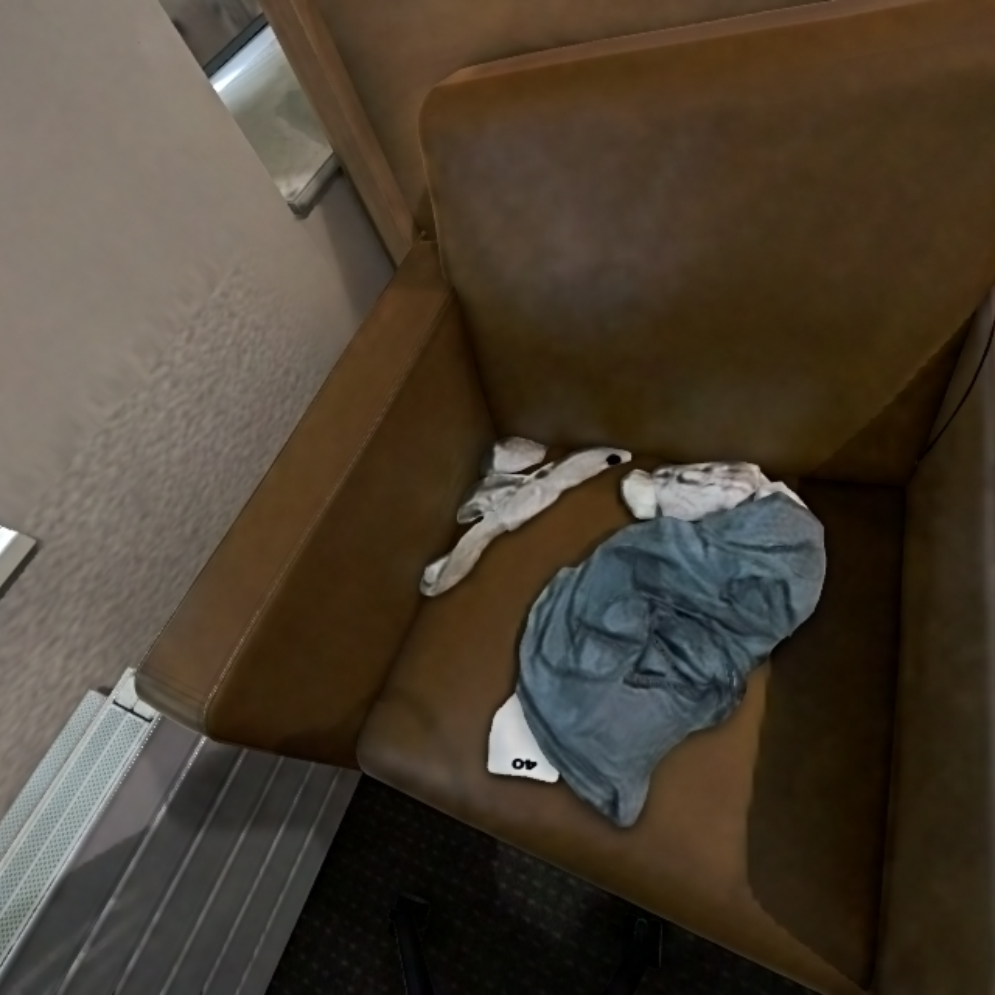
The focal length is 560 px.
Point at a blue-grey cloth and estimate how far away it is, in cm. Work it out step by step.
Position in the image: (677, 669)
Edge pixels: (544, 755), (780, 491)
Span in pixels = √((780 - 544)² + (755 - 491)²) = 354 px
True span ≈ 36.6 cm
Depth = focal length × true span / span in pixels = 560 × 36.6 / 354 = 57.9 cm
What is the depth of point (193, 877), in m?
0.671
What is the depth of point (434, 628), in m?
0.738
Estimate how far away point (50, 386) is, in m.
0.572
